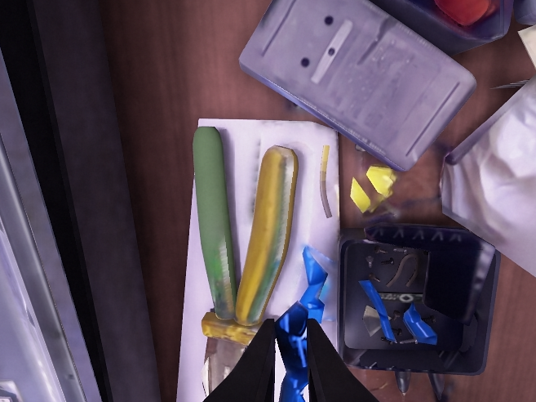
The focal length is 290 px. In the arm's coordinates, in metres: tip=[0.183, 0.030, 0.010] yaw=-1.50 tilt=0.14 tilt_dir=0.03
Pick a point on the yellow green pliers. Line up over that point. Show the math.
Yellow green pliers: at (273, 189)
Where the gripper would land: (289, 245)
Error right in the image ≈ -0.008 m
Error up in the image ≈ 0.041 m
Image right, in the arm's axes = (cos(yaw), sin(yaw)) = (cos(-1.50), sin(-1.50)) = (0.071, -0.997)
Image up, in the arm's axes = (-sin(yaw), cos(yaw)) = (0.997, 0.071)
Move = error right × image right + error up × image up = -0.008 × (0.071, -0.997) + 0.041 × (0.997, 0.071) = (0.040, 0.011) m
Goal = tip + move = (0.183, 0.030) + (0.040, 0.011) = (0.223, 0.041) m
Distance to move = √(0.040² + 0.011²) = 0.041 m
Lined up before moving (within 0.02 m)? 0.041 ≥ 0.02, so no
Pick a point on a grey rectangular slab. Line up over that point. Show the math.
Grey rectangular slab: at (365, 79)
Where the gripper would land: (289, 245)
Error right in the image ≈ 0.043 m
Error up in the image ≈ 0.097 m
Image right, in the arm's axes = (cos(yaw), sin(yaw)) = (cos(-1.50), sin(-1.50)) = (0.071, -0.997)
Image up, in the arm's axes = (-sin(yaw), cos(yaw)) = (0.997, 0.071)
Move = error right × image right + error up × image up = 0.043 × (0.071, -0.997) + 0.097 × (0.997, 0.071) = (0.100, -0.036) m
Goal = tip + move = (0.183, 0.030) + (0.100, -0.036) = (0.283, -0.006) m
Distance to move = √(0.100² + (-0.036)²) = 0.106 m
Lined up before moving (within 0.02 m)? 0.106 ≥ 0.02, so no
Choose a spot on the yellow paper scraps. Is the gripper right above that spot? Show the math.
Yellow paper scraps: at (374, 175)
Where the gripper would land: (289, 245)
Error right in the image ≈ 0.057 m
Error up in the image ≈ 0.042 m
Image right, in the arm's axes = (cos(yaw), sin(yaw)) = (cos(-1.50), sin(-1.50)) = (0.071, -0.997)
Image up, in the arm's axes = (-sin(yaw), cos(yaw)) = (0.997, 0.071)
Move = error right × image right + error up × image up = 0.057 × (0.071, -0.997) + 0.042 × (0.997, 0.071) = (0.046, -0.054) m
Goal = tip + move = (0.183, 0.030) + (0.046, -0.054) = (0.229, -0.024) m
Distance to move = √(0.046² + (-0.054)²) = 0.071 m
Lined up (within 0.02 m)? 0.071 ≥ 0.02, so no
